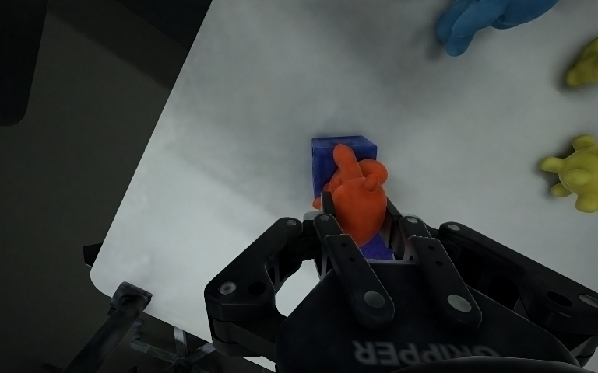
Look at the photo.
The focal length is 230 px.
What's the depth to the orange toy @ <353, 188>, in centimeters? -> approximately 14.1 centimeters
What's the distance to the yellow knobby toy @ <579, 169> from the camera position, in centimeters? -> approximately 21.7 centimeters
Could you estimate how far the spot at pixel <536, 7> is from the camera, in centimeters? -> approximately 13.4 centimeters
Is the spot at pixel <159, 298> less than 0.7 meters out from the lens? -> yes
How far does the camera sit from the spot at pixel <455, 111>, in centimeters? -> approximately 23.3 centimeters
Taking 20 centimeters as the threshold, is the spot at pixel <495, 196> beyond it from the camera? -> yes
